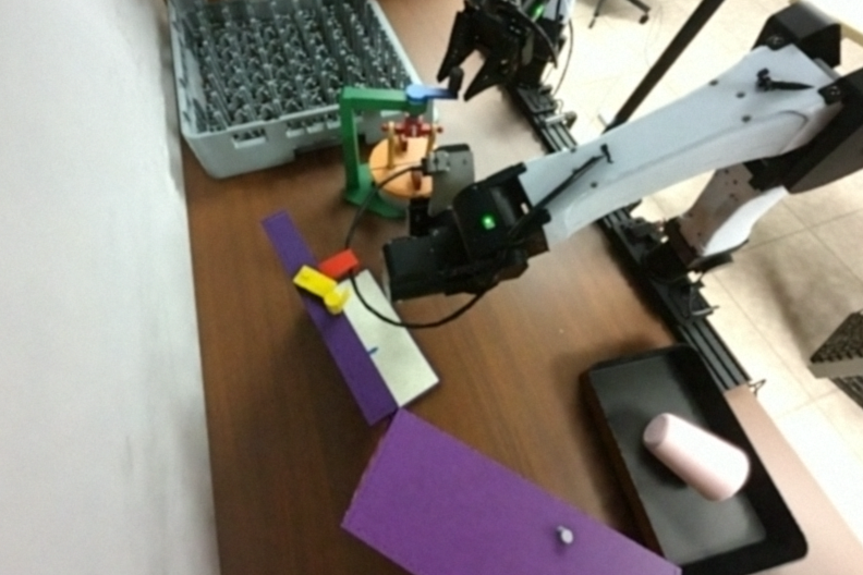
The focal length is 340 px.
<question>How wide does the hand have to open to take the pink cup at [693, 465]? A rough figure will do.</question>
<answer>7 cm</answer>
